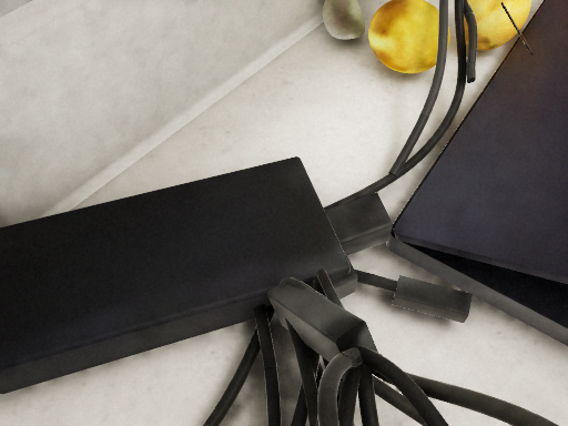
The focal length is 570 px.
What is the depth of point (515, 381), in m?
0.255
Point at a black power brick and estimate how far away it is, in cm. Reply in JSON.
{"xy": [264, 223], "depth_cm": 27.4}
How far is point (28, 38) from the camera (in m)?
0.242
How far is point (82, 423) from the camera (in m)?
0.245
